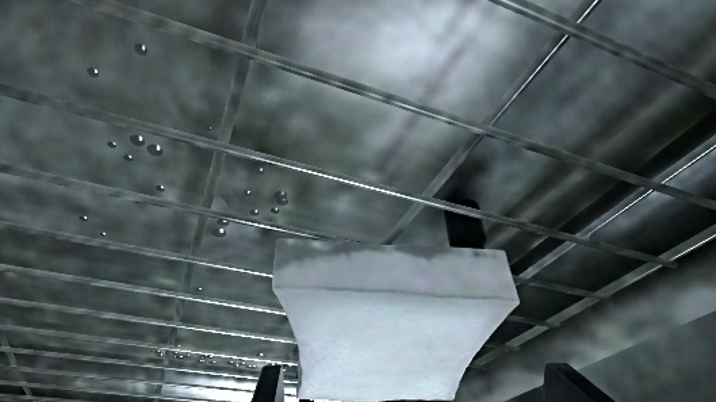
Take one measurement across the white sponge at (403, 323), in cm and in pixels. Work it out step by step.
Actual size ≈ 7.0 cm
Edge pixels: (288, 318), (496, 328)
Size in the image = √((496 - 288)² + (328 - 318)²) = 208 px
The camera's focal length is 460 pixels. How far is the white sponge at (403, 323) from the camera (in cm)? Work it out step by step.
Distance = focal length × actual size / size in the image = 460 × 7.0 / 208 = 15.5 cm
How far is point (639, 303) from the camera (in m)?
0.193
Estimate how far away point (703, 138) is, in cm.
15.1
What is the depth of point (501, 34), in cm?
12.3
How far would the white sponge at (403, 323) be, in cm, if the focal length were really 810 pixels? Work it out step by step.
Distance = focal length × actual size / size in the image = 810 × 7.0 / 208 = 27.3 cm
